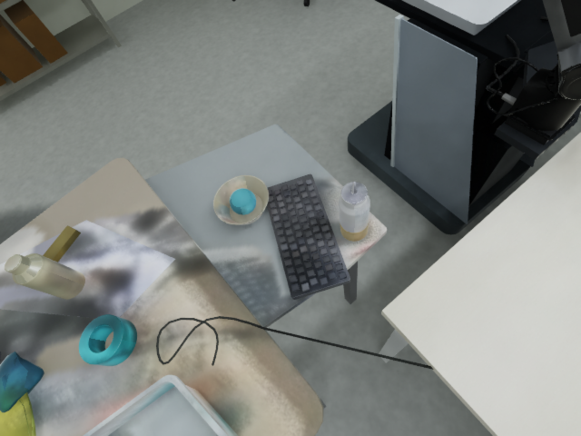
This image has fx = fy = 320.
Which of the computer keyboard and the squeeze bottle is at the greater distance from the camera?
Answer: computer keyboard
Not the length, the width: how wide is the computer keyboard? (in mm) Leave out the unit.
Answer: 127
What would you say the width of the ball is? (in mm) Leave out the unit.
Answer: 61
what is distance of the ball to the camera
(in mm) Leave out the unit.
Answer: 762
